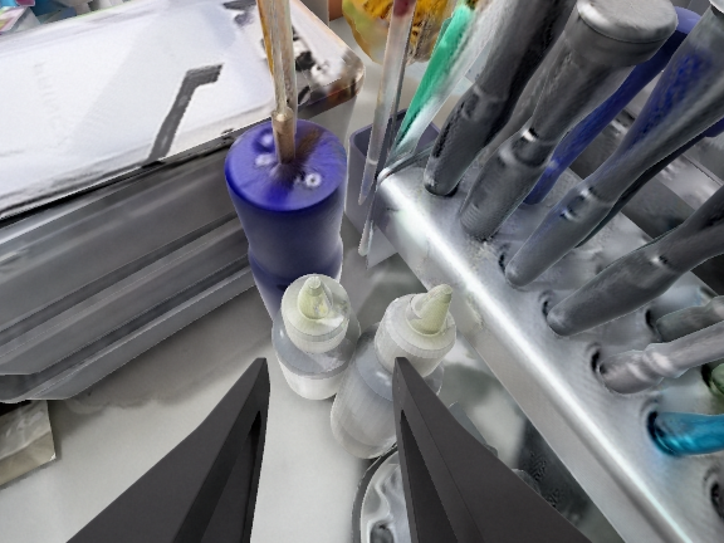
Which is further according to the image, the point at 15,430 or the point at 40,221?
the point at 15,430

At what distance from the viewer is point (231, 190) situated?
98 millimetres

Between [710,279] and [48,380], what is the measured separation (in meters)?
0.28

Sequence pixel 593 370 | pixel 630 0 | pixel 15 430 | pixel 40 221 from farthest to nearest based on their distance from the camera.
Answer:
pixel 15 430, pixel 593 370, pixel 40 221, pixel 630 0

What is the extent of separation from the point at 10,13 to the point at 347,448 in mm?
404

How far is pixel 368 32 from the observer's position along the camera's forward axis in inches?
8.55

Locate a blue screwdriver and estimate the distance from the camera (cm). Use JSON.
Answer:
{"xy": [709, 440], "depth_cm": 9.9}

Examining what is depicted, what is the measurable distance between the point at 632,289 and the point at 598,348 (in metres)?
0.04

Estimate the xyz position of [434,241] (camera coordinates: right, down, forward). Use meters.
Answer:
(0.026, -0.011, 0.135)

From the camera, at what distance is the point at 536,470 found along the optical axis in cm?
18.4

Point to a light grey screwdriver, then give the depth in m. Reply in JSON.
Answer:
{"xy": [658, 365], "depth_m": 0.101}

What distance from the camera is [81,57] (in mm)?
123

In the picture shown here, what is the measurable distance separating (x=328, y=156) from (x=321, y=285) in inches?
1.49

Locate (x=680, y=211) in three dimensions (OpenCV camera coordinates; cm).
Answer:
(13.8, -2.6, 17.0)

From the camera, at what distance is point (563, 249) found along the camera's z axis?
105 millimetres

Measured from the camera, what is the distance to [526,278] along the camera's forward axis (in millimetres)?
119

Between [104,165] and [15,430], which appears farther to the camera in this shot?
[15,430]

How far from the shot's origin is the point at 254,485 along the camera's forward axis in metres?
0.09

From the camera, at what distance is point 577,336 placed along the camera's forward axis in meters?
0.12
